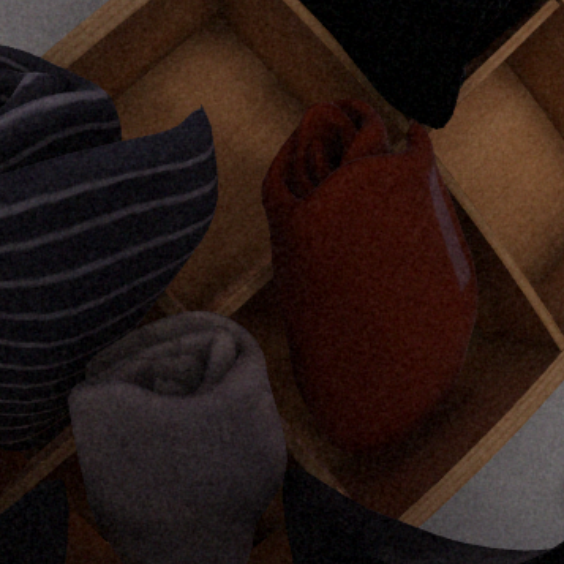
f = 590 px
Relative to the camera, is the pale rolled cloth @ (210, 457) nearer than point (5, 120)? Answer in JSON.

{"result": false}

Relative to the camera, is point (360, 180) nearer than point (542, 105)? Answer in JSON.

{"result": true}

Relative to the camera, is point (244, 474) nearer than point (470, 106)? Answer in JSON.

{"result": true}

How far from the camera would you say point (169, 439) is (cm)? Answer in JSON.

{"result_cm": 11.5}

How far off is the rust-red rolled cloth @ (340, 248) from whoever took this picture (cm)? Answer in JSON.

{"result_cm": 11.2}

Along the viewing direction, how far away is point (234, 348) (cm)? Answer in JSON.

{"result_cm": 12.8}

